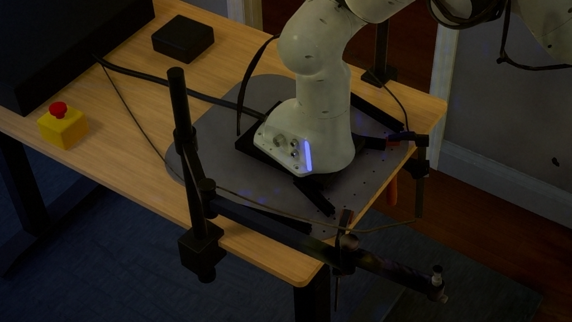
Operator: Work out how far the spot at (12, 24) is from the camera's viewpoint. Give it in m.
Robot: About 2.08 meters from the camera.
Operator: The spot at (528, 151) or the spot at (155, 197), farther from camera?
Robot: The spot at (528, 151) is further away.
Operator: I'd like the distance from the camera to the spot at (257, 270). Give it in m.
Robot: The camera is 2.56 meters from the spot at (257, 270).
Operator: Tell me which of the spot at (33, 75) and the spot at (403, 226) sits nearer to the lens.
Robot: Should be the spot at (33, 75).
